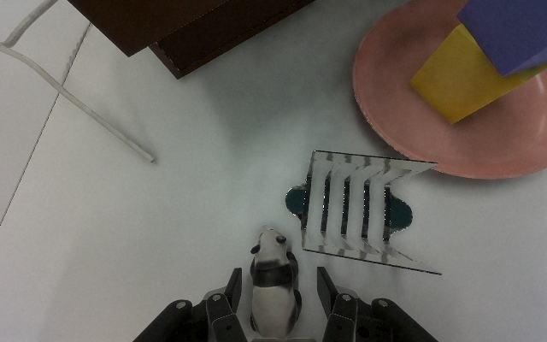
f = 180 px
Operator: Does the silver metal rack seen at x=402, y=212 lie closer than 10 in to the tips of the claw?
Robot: Yes.
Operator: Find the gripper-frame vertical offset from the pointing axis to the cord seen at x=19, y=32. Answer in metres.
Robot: 0.257 m up.
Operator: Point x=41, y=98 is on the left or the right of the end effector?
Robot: Left.
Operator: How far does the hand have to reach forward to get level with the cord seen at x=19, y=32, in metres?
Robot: 0.053 m.
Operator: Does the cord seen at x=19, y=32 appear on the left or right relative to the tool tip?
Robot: Left.
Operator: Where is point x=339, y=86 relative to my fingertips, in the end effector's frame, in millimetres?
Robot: 71 mm to the right / 188 mm up / 47 mm forward.
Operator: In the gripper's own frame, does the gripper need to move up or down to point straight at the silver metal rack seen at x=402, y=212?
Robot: Up.
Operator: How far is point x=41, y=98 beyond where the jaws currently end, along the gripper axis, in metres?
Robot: 0.096 m.
